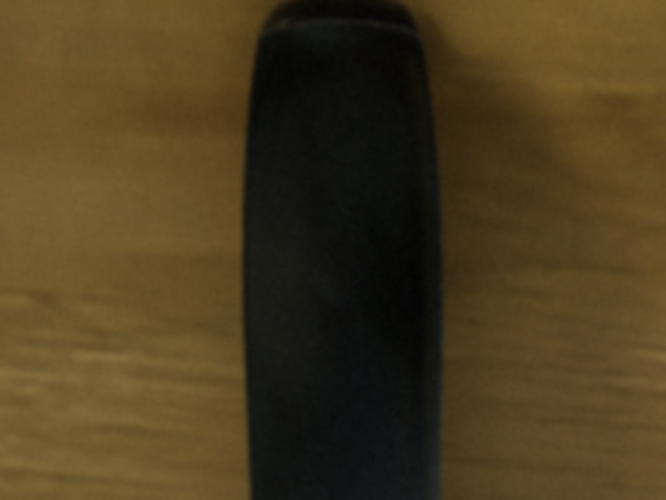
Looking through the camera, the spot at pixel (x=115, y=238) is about 21 centimetres away.
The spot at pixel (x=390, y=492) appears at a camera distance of 16 centimetres.
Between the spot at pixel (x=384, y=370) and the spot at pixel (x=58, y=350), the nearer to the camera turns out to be the spot at pixel (x=384, y=370).
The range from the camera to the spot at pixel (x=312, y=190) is 16 centimetres.
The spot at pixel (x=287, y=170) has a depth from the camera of 16 centimetres.
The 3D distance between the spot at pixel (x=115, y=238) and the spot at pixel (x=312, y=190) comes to 6 centimetres.
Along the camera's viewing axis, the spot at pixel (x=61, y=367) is 22 centimetres out.
